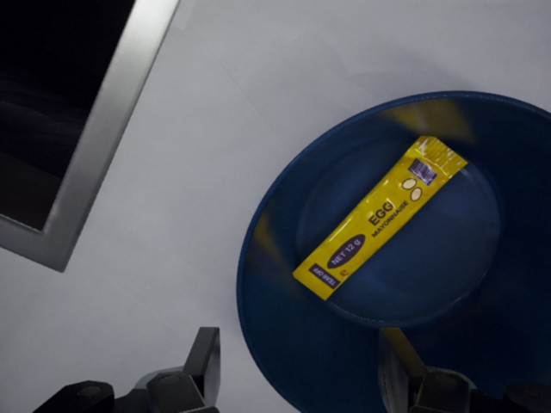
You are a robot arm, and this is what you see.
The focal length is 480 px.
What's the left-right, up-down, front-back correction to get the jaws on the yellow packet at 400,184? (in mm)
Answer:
58 right / 52 up / 90 forward
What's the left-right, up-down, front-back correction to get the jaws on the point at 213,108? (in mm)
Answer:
40 left / 91 up / 94 forward
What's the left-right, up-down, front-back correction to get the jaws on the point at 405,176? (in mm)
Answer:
60 right / 56 up / 88 forward
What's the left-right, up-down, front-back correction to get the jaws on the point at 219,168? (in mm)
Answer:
39 left / 60 up / 100 forward
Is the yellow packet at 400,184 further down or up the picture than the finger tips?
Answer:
up
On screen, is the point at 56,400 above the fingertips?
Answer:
no
